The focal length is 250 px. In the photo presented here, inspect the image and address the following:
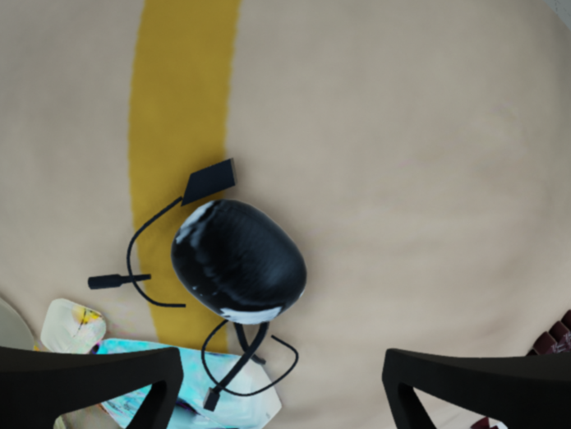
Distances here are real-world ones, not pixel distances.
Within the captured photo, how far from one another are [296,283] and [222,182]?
0.057m

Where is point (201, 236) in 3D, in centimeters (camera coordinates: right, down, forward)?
(-3.5, 0.9, 10.2)

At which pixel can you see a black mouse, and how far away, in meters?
[250,285], 0.107 meters

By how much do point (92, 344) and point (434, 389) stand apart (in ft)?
0.790

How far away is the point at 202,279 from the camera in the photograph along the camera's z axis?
106 mm

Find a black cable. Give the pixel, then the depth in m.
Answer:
(242, 341), 0.136 m

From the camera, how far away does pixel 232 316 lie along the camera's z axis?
11.5 cm

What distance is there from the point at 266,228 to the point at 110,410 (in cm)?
25.1

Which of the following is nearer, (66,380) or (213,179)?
(66,380)

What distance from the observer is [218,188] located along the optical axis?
114mm

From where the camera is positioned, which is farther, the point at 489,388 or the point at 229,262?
the point at 229,262

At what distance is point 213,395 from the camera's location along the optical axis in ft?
0.410

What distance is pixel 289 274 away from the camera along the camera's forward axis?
4.29 inches

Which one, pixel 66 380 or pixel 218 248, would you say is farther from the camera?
pixel 218 248

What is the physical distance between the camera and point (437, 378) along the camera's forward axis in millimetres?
44

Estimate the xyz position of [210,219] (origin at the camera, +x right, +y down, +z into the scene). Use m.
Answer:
(-0.031, 0.002, 0.102)

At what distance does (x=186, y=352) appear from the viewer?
154mm

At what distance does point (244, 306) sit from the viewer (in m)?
0.111
